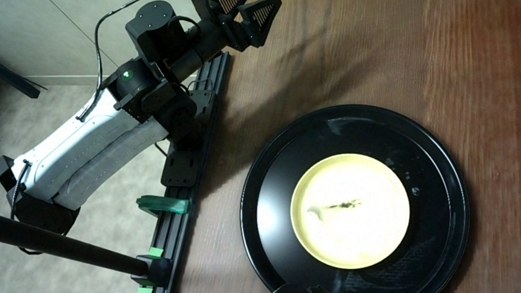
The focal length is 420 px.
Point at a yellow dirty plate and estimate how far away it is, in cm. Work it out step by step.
Pixel: (357, 214)
Edges: (291, 211), (409, 211)
Apparent span = 409 - 291 = 118 px
Actual span ≈ 18.6 cm
Distance from the camera = focal length × actual span / apparent span = 420 × 18.6 / 118 = 66.2 cm
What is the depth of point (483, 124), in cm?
69.5
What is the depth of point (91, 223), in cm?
168.1
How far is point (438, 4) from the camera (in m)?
0.82
